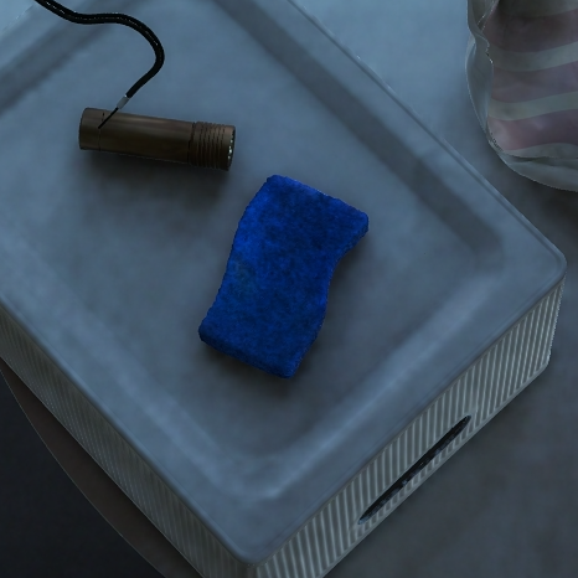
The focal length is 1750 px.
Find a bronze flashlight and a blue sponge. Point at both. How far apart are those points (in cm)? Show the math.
Bronze flashlight: at (187, 139), depth ≈ 103.6 cm
Blue sponge: at (267, 274), depth ≈ 101.3 cm
Offset across the image ≈ 9.3 cm
Depth offset = 103.6 − 101.3 = 2.3 cm
Total distance = √(offset across the image² + depth offset²) = √(9.3² + 2.3²) = 9.6 cm
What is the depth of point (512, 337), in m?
1.041
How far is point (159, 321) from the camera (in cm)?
102.6
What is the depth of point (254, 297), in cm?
100.8
